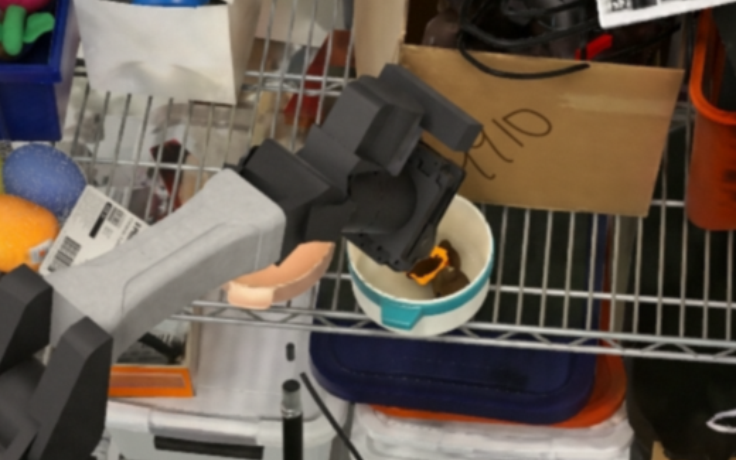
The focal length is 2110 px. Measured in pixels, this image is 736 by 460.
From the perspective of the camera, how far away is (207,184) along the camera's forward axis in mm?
1527

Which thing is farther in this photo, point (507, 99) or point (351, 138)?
point (507, 99)

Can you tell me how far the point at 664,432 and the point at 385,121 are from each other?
69.8 centimetres

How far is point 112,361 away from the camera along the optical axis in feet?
4.751

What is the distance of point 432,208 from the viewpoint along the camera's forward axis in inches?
66.53

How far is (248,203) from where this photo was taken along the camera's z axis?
59.74 inches

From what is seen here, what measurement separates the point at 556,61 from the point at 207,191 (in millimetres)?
350

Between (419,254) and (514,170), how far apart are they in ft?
0.422

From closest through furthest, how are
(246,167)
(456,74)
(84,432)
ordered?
(84,432)
(246,167)
(456,74)

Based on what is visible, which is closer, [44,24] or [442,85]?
[442,85]

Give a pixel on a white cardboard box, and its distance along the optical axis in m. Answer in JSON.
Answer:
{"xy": [153, 64], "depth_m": 1.927}

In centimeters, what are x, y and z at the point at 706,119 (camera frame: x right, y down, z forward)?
(27.4, -8.9, 170.2)

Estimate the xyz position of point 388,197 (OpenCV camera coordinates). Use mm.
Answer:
(16, -25, 1650)

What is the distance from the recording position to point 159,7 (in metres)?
1.854

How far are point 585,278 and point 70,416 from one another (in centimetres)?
93.4

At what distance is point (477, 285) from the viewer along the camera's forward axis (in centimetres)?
177.2

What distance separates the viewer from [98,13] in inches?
73.89

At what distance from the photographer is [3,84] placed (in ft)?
6.106
